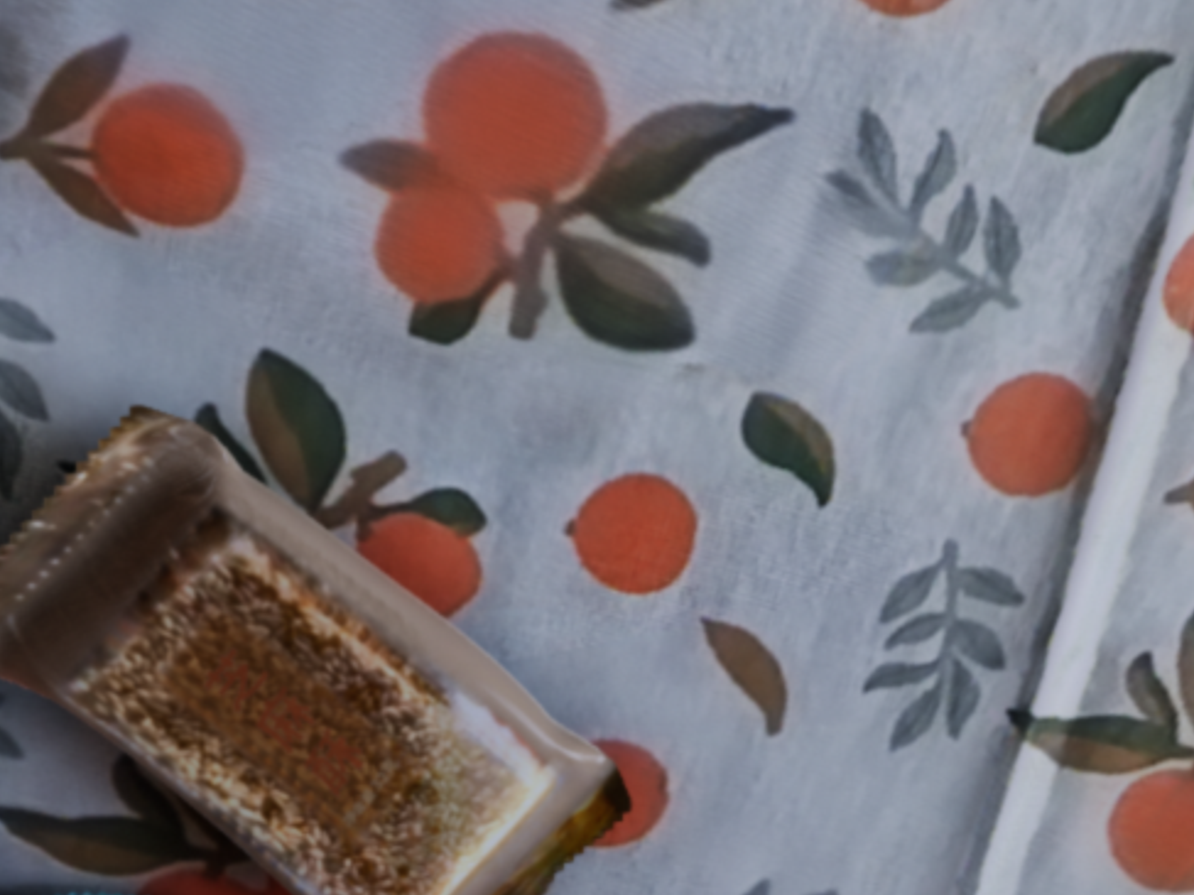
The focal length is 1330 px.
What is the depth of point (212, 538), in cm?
20.1
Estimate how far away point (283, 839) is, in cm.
21.5
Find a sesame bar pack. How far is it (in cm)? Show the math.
Pixel: (226, 599)
Opposite edges: (201, 811), (387, 575)
Size in the image = sqrt((387 - 201)^2 + (811 - 575)^2) = 300 px
Actual size: about 4.8 cm
Distance from the camera = focal length * actual size / size in the image = 1330 * 4.8 / 300 = 21.3 cm
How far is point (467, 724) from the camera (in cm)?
21.3
